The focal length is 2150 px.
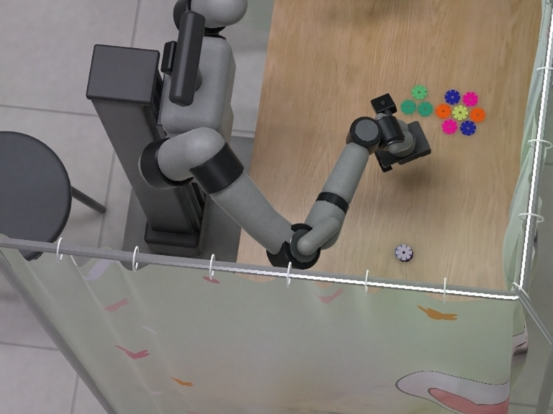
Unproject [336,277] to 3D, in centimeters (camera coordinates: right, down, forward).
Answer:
(9.2, 10.8, 328.8)

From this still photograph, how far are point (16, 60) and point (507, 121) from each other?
1472mm

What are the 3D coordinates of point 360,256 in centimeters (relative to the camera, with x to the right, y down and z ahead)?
(17.3, 10.2, 444.4)

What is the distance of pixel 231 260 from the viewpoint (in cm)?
503.5

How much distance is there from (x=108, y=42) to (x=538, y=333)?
130.2 cm

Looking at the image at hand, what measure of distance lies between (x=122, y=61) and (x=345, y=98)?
0.63m

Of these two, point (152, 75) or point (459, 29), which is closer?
point (152, 75)

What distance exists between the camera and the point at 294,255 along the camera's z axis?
402.7 cm

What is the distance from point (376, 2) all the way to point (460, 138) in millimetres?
355

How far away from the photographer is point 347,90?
14.922ft

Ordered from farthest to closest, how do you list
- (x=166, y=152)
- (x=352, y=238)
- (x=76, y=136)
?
(x=76, y=136)
(x=352, y=238)
(x=166, y=152)

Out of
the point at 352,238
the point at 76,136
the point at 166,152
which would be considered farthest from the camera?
the point at 76,136

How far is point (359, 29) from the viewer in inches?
180.55

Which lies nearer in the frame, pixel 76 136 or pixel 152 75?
pixel 152 75

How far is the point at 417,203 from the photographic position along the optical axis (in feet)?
14.66

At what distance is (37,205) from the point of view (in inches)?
189.74

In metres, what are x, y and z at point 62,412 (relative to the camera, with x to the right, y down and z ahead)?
(-0.513, 0.492, 5.152)

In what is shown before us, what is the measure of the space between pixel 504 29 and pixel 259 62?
964 millimetres

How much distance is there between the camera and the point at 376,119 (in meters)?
4.24

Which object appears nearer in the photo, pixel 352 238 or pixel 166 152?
pixel 166 152

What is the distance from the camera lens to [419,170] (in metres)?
4.49

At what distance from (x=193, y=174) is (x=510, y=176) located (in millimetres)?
810

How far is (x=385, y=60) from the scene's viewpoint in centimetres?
456.2
